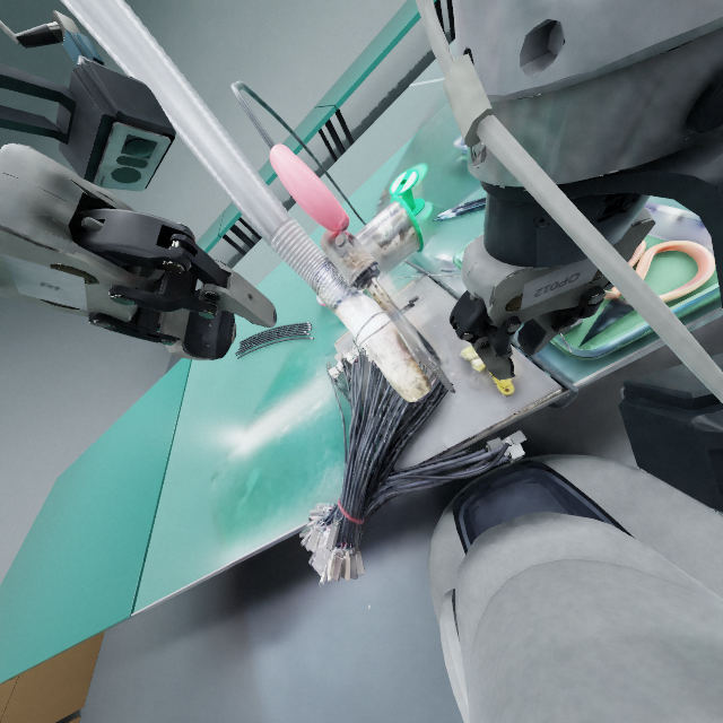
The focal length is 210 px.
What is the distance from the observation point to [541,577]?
0.516 ft

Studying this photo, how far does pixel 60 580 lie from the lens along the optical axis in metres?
0.619

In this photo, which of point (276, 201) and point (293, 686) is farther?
point (293, 686)

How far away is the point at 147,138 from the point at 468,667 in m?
0.446

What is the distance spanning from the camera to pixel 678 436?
6.4 cm

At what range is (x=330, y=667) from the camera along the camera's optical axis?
810mm

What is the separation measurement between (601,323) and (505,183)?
0.763 feet

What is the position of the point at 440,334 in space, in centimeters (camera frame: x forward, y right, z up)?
(30.0, 11.2, 3.8)

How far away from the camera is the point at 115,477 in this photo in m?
0.725

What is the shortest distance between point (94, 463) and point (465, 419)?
149.6 centimetres

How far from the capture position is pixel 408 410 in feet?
0.894

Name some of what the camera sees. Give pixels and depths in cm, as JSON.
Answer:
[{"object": "stained white pipe", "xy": [409, 385], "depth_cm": 19.2}, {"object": "orange handled scissors", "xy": [705, 264], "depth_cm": 18.5}, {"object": "soldering iron", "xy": [281, 157], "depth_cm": 15.6}]

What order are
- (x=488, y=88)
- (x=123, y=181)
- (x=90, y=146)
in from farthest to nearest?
(x=123, y=181), (x=90, y=146), (x=488, y=88)

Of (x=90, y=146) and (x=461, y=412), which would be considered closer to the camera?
(x=90, y=146)

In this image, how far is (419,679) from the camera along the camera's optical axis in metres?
0.680

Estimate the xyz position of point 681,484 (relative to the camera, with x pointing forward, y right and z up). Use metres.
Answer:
(0.068, 0.104, -0.040)

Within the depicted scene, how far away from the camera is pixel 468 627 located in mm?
186

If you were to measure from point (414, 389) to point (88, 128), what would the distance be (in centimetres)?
26.4
